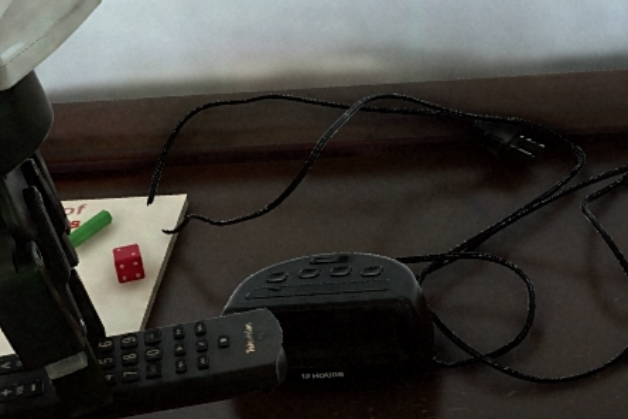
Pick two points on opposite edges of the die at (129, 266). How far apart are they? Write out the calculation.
Actual size: about 1.8 cm
Edges: (125, 246), (132, 281)
Apparent size = sqrt((132 - 125)^2 + (281 - 246)^2) = 36 px
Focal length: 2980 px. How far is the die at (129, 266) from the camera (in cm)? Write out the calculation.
Depth = focal length * actual size / apparent size = 2980 * 1.8 / 36 = 149.0 cm
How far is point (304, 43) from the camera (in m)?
1.62
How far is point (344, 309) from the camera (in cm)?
139.1
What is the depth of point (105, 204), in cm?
157.6
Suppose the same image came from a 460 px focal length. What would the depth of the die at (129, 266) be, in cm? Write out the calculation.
Depth = focal length * actual size / apparent size = 460 * 1.8 / 36 = 23.0 cm
